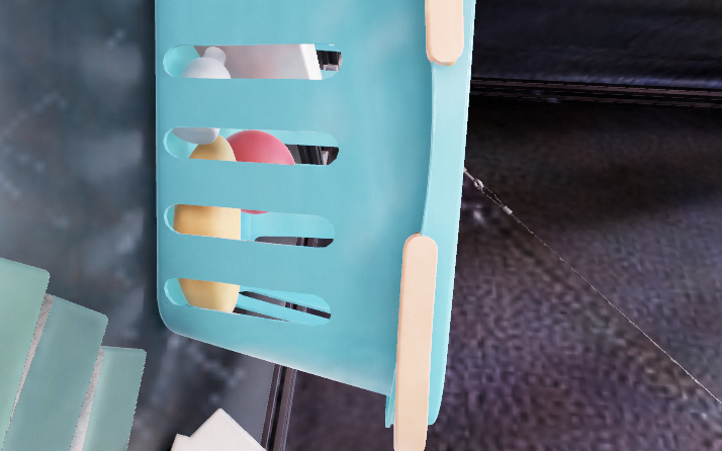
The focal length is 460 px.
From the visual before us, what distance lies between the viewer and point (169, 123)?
0.193 metres

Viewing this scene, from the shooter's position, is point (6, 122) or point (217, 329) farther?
point (217, 329)

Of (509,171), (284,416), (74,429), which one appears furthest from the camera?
(509,171)

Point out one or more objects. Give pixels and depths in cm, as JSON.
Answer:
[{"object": "blue basket", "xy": [380, 292], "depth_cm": 17.8}]

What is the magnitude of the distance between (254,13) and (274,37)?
1.3cm

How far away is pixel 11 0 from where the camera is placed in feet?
0.418

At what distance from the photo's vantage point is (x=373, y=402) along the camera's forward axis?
0.442m

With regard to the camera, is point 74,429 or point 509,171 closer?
point 74,429

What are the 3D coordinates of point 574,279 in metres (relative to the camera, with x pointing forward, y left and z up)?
(0.495, -0.235, -0.059)

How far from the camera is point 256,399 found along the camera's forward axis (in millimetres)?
385

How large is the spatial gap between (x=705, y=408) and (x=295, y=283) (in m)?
0.455

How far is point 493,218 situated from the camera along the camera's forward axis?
0.535 metres

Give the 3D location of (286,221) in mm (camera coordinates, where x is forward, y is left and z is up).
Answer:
(323, 52, 2)

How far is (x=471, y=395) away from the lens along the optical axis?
0.441 meters

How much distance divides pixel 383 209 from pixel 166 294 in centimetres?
10.6

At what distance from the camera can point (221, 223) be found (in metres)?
0.209

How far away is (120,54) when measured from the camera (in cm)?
17.6

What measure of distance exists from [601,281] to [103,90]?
0.494m
